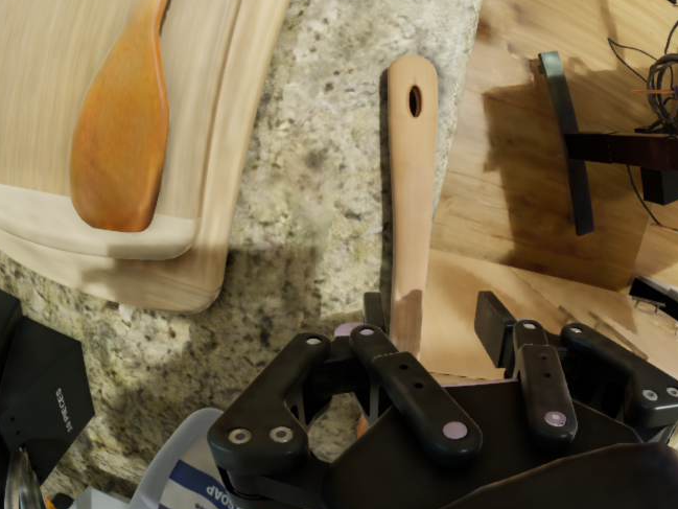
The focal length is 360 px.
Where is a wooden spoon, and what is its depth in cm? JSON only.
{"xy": [408, 208], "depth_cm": 20.9}
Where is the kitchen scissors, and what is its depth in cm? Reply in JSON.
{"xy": [23, 477], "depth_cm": 13.8}
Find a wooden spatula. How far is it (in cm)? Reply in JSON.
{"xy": [124, 189], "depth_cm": 18.1}
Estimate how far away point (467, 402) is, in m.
0.09
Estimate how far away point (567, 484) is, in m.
0.03
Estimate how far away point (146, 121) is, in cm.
16.6
